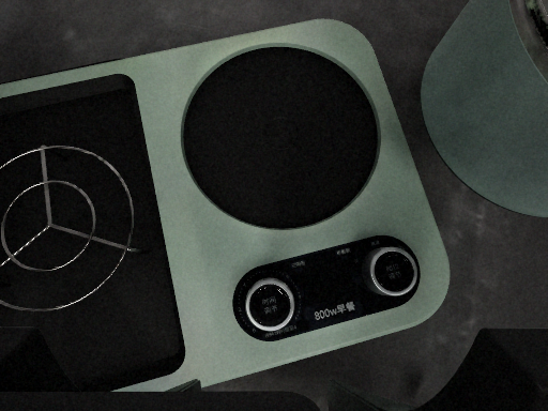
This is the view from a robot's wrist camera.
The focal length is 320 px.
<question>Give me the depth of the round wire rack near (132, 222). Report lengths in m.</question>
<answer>Approximately 0.211 m.</answer>
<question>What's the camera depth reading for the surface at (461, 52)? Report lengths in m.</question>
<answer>Approximately 0.171 m.</answer>
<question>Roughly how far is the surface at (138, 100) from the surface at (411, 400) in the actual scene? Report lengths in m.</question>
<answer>Estimated: 0.331 m.</answer>
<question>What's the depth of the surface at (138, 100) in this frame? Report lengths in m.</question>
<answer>Around 0.253 m.</answer>
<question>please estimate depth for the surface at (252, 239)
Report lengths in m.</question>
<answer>Depth: 0.233 m.</answer>
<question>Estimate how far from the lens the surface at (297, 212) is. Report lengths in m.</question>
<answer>Looks like 0.243 m.</answer>
